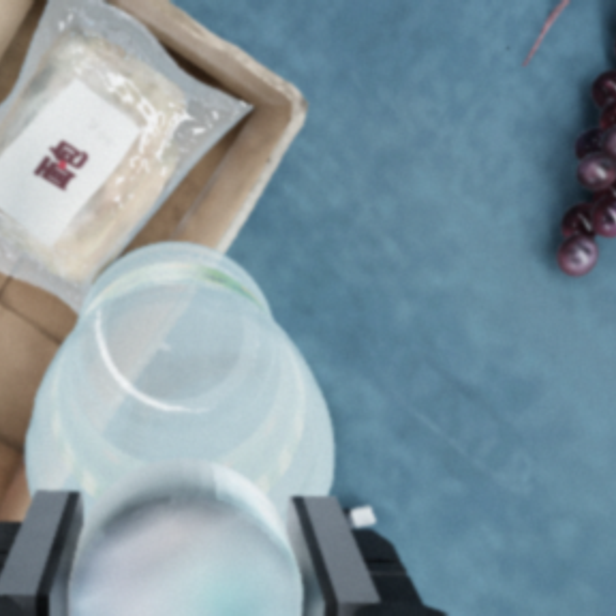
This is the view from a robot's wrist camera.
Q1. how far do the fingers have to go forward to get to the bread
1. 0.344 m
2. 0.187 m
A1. 1

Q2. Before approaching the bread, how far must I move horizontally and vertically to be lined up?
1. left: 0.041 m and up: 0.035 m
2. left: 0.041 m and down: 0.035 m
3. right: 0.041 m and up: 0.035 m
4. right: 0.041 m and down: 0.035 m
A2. 1

